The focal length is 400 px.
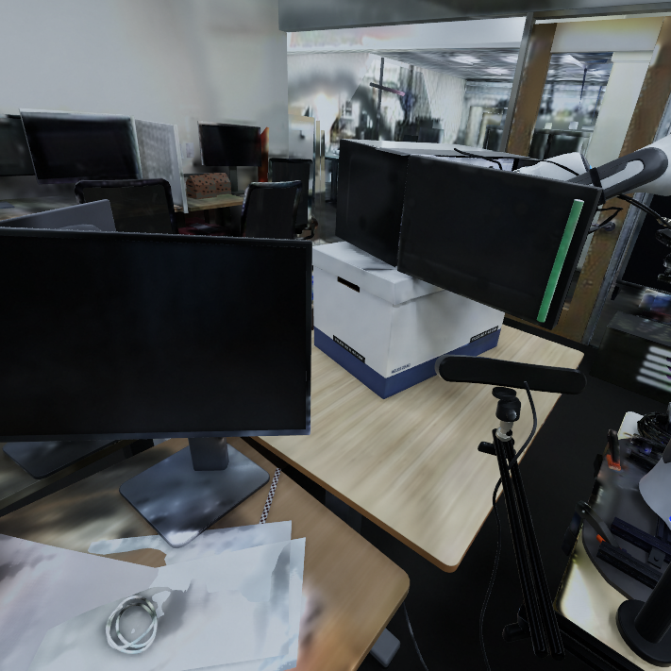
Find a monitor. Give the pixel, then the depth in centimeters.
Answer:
(9,301), 59.6 centimeters

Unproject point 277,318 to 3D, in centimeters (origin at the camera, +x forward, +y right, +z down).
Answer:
(60.8, -7.9, -2.8)

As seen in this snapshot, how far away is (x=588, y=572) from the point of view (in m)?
0.656

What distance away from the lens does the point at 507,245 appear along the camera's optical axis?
0.667 m

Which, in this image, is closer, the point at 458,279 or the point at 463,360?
the point at 463,360

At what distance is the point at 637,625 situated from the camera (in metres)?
0.554

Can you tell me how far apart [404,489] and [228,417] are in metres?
0.348

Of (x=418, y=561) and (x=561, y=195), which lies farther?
(x=418, y=561)

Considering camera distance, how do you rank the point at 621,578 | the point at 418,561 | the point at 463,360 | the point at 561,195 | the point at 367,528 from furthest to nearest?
the point at 367,528
the point at 418,561
the point at 621,578
the point at 561,195
the point at 463,360

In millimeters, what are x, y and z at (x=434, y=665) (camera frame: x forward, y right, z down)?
(1185, 303, 967)

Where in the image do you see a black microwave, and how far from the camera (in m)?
(499,265), 0.690 m

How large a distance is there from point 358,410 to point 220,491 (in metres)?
0.334

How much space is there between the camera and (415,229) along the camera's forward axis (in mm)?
800

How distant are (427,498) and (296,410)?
296 mm

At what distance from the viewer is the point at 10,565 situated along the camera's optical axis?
706 mm

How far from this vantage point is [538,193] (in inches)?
23.65

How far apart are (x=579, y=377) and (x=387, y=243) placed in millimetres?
547

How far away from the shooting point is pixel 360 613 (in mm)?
623

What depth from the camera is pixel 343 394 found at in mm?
1011
